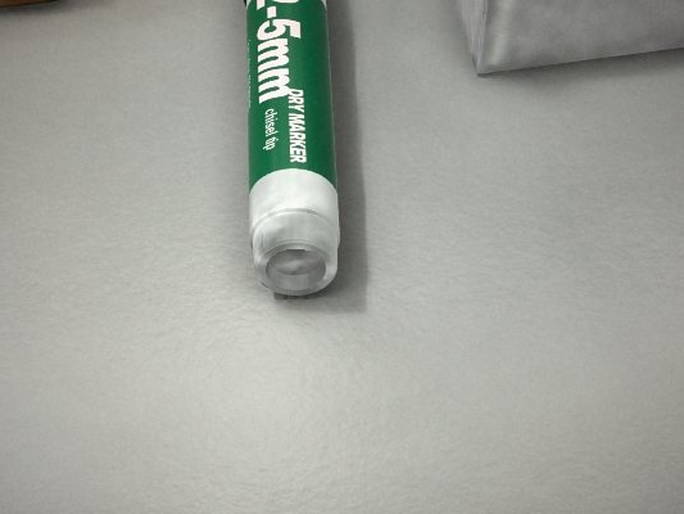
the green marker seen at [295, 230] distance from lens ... 44.4 cm
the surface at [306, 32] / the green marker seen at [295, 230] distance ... 6.5 cm
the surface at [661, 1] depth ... 51.1 cm
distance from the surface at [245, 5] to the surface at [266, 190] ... 7.9 cm
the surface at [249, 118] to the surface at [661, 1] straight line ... 10.5 cm
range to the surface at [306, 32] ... 49.1 cm
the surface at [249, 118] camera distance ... 47.8 cm
